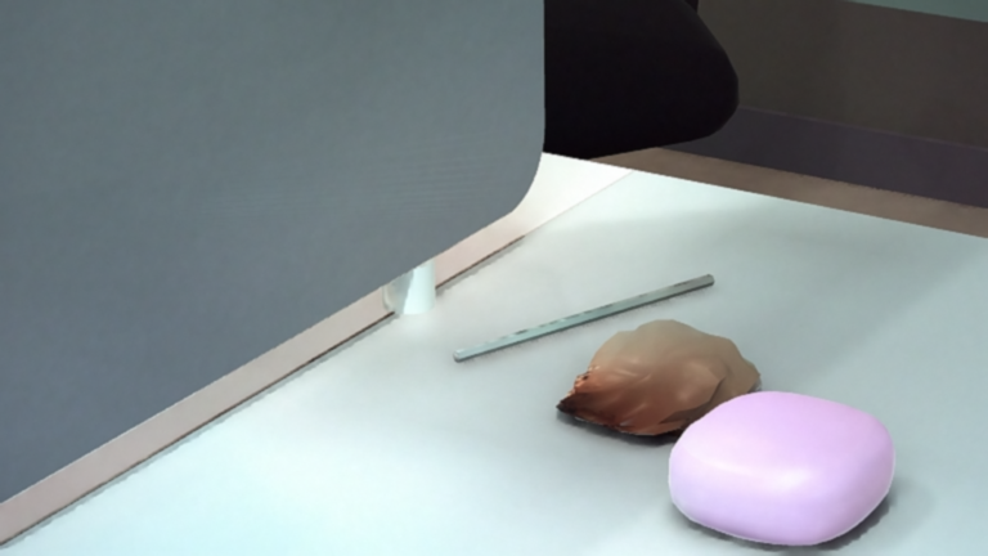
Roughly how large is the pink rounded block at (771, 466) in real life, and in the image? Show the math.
Actual size ≈ 8.0 cm
Endpoints: (671, 450), (889, 486)
Size in the image = sqrt((889 - 671)^2 + (486 - 450)^2) = 221 px
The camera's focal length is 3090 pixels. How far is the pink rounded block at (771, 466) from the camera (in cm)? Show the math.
Distance = focal length * actual size / size in the image = 3090 * 8.0 / 221 = 111.9 cm
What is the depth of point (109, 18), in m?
1.098
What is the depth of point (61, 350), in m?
1.107
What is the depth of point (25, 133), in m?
1.068
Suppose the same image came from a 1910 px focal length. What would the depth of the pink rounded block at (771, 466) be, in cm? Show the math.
Distance = focal length * actual size / size in the image = 1910 * 8.0 / 221 = 69.1 cm
